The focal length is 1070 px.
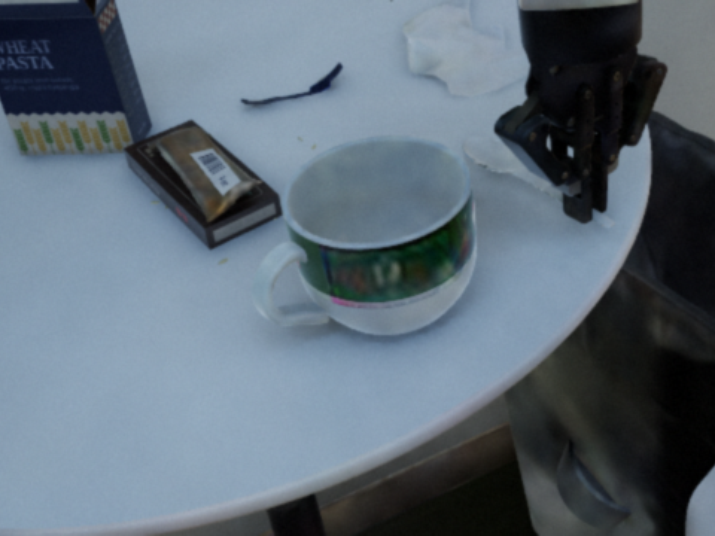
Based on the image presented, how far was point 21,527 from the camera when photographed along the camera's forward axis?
613mm

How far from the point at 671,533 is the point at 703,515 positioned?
3.847 feet

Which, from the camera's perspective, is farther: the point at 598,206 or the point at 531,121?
the point at 598,206

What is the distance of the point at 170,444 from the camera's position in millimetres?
646

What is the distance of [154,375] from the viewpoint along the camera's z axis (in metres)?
0.70

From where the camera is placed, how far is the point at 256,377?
2.231 feet

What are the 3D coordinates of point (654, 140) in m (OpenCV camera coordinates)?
(0.387, -0.166, 1.381)

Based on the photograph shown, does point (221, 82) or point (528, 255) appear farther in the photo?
point (221, 82)

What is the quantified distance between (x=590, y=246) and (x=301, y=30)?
44.7 centimetres

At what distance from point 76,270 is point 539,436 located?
3.104 ft

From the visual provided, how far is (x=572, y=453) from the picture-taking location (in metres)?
1.48

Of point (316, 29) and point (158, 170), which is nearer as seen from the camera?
point (158, 170)

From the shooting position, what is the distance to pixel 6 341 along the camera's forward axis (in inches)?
29.36

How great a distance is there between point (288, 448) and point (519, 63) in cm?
45.9

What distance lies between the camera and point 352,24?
105.0cm

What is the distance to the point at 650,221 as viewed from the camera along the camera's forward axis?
1461 millimetres

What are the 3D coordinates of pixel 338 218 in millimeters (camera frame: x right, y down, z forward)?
(-13, -34, 735)
